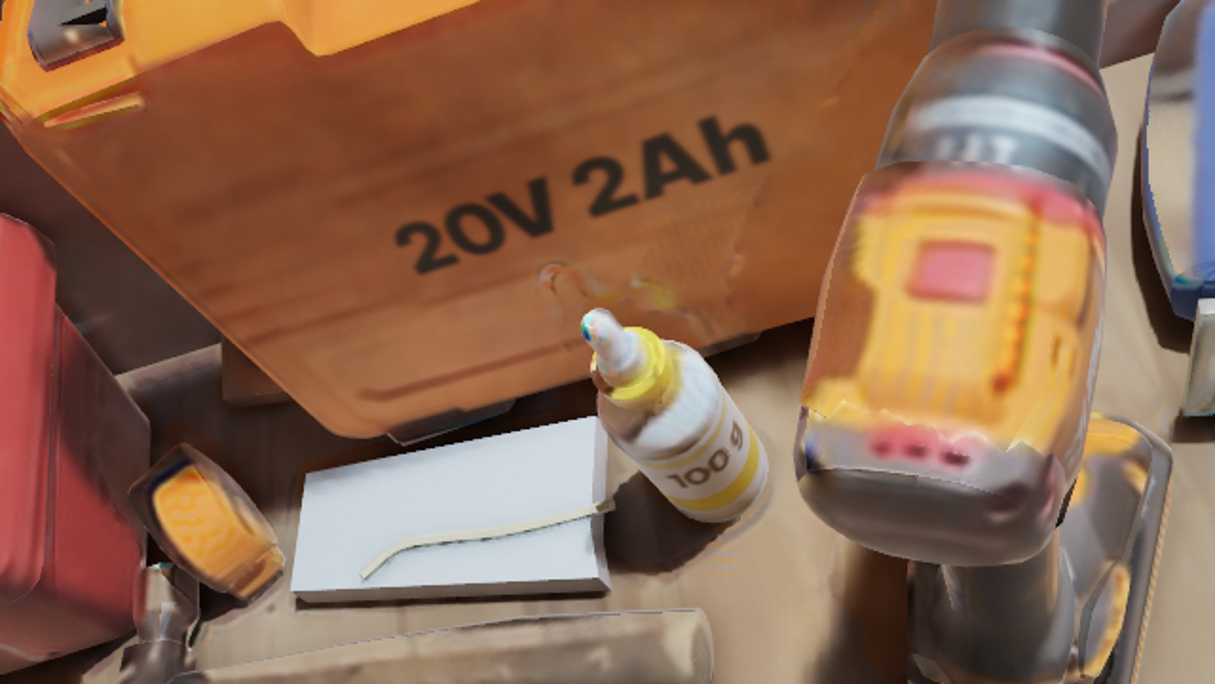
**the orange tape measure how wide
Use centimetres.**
About 7.2 centimetres

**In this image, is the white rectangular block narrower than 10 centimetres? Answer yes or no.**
Yes

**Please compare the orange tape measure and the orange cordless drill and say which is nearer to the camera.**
The orange cordless drill

